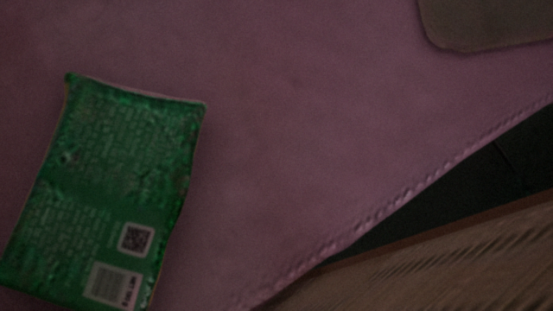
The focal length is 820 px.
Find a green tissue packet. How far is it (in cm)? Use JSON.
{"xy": [111, 199], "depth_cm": 48.1}
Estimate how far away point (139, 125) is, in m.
0.496
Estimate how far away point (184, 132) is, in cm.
50.2
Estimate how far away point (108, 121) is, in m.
0.493
